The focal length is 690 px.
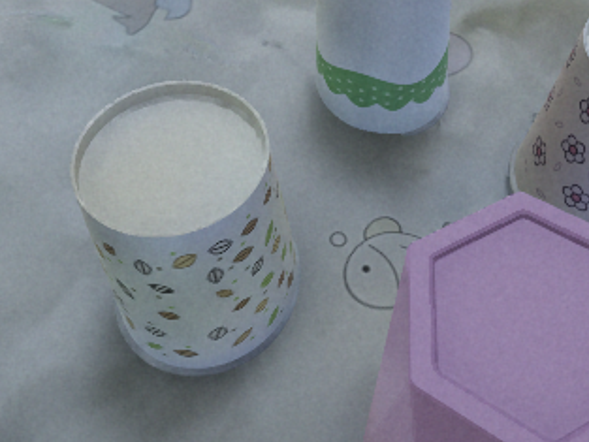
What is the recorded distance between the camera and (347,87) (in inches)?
10.41

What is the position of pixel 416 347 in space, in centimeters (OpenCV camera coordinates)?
(2.2, 2.2, 12.8)

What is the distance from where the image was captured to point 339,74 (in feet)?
0.86

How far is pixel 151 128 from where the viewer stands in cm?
20.1

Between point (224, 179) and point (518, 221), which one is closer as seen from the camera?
point (518, 221)

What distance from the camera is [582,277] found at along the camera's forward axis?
132 mm

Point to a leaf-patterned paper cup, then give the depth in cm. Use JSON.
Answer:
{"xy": [185, 277], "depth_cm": 18.9}

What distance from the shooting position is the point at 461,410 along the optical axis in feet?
0.40

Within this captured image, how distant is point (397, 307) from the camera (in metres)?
0.15

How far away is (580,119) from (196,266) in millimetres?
128

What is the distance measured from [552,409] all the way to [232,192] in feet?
0.32

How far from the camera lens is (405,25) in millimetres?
233

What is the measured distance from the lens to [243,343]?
0.23 metres

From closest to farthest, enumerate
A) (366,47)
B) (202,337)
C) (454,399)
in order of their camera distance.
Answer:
(454,399), (202,337), (366,47)

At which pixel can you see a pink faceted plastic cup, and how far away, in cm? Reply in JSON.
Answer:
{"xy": [493, 367], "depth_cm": 12.6}

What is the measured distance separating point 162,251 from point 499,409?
0.302 ft

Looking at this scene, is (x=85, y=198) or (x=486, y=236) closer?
(x=486, y=236)

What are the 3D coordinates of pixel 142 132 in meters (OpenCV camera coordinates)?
(-0.044, -0.026, 0.200)

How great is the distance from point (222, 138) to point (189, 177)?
0.02 m
